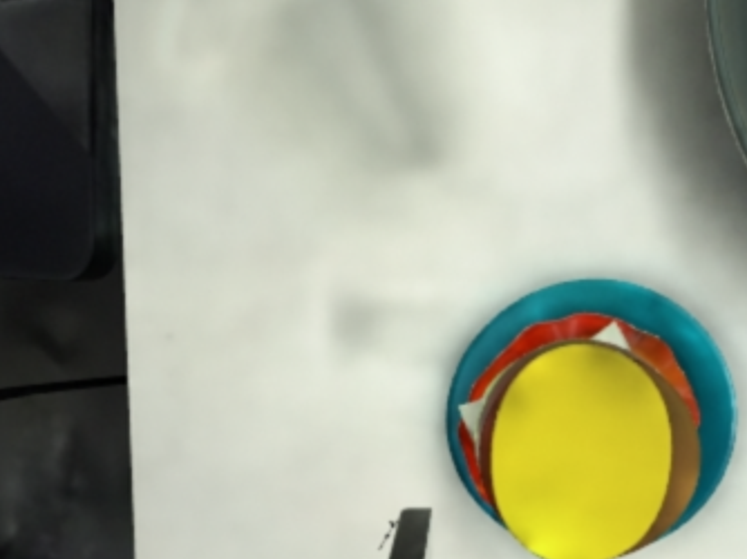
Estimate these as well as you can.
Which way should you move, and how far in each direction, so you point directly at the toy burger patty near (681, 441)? Shift it 0.030 meters right and 0.012 meters up.
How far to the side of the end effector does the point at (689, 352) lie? Estimate: 0.041 meters right.
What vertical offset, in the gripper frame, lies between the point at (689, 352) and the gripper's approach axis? Should be 0.034 meters up.
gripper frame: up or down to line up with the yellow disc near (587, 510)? Shift down.
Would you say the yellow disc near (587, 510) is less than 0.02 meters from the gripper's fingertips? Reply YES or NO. NO
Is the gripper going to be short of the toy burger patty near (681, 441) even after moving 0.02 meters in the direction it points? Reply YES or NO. YES
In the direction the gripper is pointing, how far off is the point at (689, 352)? 0.061 meters from the fingertips.
